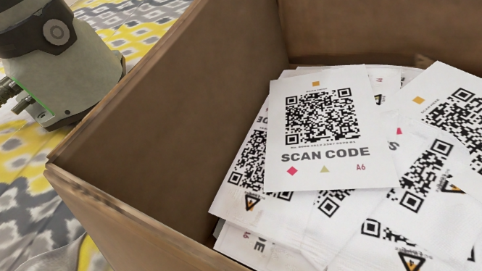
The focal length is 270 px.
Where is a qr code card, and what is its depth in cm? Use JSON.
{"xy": [472, 122], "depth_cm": 22.2}
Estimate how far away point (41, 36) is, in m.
0.361
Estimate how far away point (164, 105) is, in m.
0.201
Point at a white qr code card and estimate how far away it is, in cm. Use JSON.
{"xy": [346, 132], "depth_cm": 24.9}
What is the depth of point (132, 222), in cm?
10.4
